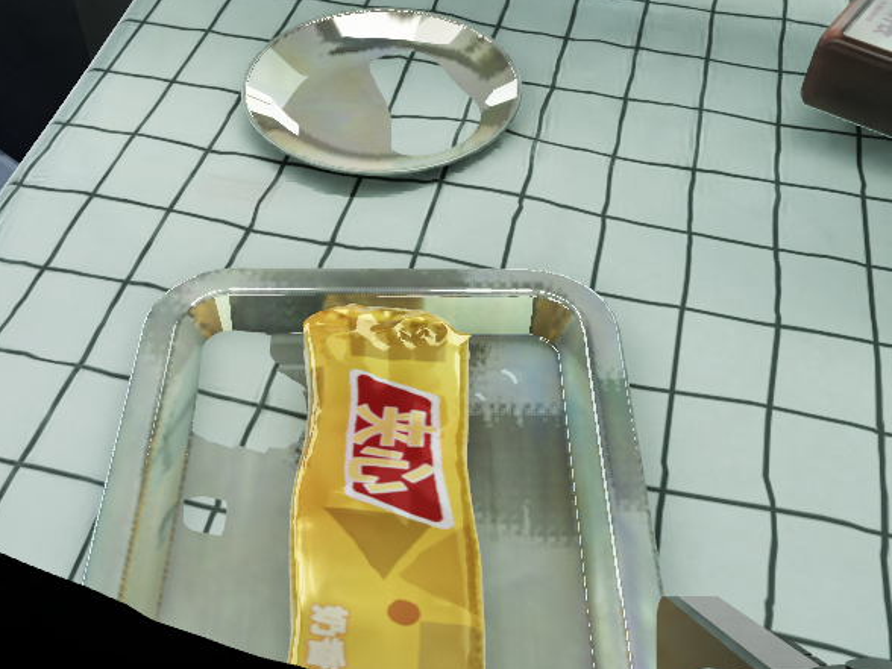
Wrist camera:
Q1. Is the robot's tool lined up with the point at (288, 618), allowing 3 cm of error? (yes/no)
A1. no

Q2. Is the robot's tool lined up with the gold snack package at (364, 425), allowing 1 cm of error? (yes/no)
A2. no

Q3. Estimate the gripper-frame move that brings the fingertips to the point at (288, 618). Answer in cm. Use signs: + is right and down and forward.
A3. (-2.7, 3.6, 18.1)

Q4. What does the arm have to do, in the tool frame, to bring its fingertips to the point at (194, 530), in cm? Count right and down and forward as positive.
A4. (-6.2, 1.1, 20.2)

